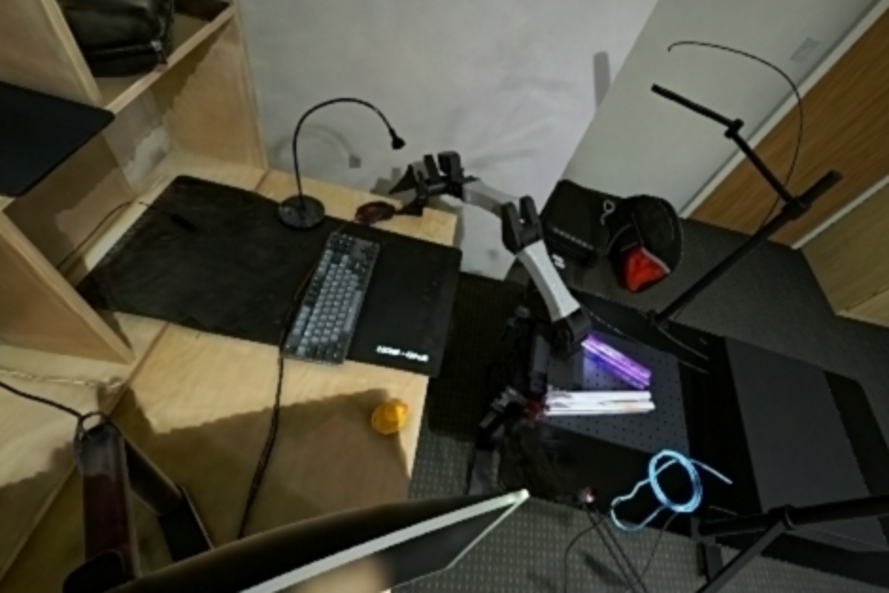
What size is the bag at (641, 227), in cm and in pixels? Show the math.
Actual size ≈ 53.3 cm
Endpoints: (636, 194), (652, 288)
Size in pixels = sqrt((652 - 636)^2 + (288 - 194)^2) = 95 px
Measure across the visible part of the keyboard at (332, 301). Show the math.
Actual size ≈ 13.3 cm
Endpoints: (305, 293), (360, 310)
Size in pixels = sqrt((360 - 305)^2 + (310 - 293)^2) = 58 px
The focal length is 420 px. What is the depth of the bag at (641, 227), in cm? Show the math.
Distance from the camera = focal length * actual size / size in pixels = 420 * 53.3 / 95 = 235.6 cm
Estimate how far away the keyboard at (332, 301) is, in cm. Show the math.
Distance from the camera = focal length * actual size / size in pixels = 420 * 13.3 / 58 = 96.3 cm
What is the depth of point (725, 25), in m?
2.047
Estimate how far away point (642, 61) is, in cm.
220.5
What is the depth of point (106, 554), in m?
0.420
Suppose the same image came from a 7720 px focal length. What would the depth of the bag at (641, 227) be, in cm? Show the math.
Distance from the camera = focal length * actual size / size in pixels = 7720 * 53.3 / 95 = 4331.3 cm
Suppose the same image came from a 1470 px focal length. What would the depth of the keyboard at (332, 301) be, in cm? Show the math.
Distance from the camera = focal length * actual size / size in pixels = 1470 * 13.3 / 58 = 337.1 cm
